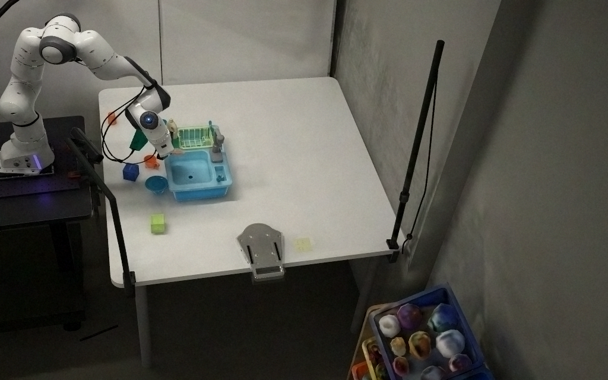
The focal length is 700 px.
Tell me how far into the scene the spot at pixel (74, 303) sits, measured from the camera.
3.21 m

Which one's further back, the spot at pixel (212, 104) or the blue plate seen at (155, 181)?
the spot at pixel (212, 104)

Which is nearer in depth, the spot at pixel (549, 278) or the spot at pixel (43, 253)?
the spot at pixel (549, 278)

